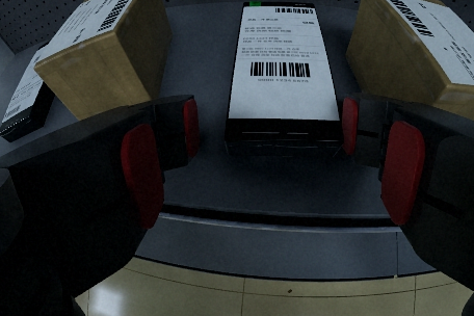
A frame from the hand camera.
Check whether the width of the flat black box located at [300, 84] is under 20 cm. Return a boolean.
True
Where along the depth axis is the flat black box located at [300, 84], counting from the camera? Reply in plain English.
The flat black box located at [300, 84] has a depth from the camera of 16.7 cm.
